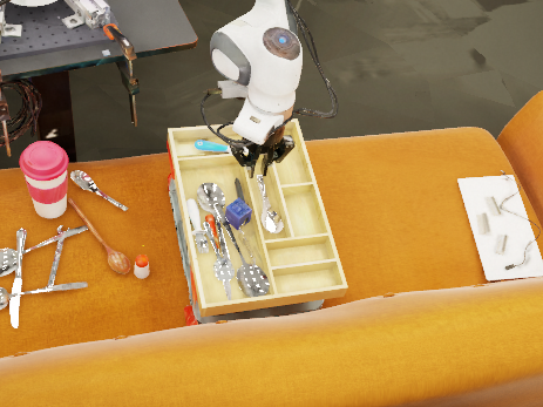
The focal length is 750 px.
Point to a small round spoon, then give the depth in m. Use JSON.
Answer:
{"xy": [226, 272], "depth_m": 1.525}

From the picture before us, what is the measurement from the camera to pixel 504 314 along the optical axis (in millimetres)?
1225

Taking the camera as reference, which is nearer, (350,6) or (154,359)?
(154,359)

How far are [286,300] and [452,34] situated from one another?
6.119ft

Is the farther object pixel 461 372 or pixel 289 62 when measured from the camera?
pixel 289 62

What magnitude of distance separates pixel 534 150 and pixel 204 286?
0.998 metres

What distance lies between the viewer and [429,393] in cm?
116.5

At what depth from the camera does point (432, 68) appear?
2863 millimetres

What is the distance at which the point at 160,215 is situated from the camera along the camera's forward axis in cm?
173.2

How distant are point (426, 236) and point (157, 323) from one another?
681 millimetres

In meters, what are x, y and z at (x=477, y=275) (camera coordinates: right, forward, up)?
(0.495, 1.783, -0.172)

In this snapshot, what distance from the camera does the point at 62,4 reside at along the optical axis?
64.96 inches

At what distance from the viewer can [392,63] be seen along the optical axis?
284.5cm

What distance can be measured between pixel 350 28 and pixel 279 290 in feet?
5.460

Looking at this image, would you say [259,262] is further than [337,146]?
No

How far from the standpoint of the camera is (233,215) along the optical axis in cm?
156.9

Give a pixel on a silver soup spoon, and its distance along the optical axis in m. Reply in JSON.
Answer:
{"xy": [277, 225], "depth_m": 1.616}

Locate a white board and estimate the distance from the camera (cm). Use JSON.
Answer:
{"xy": [499, 199], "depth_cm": 189.3}

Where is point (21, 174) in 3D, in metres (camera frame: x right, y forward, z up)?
(-0.582, 1.770, 0.068)

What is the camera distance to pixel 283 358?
1123mm
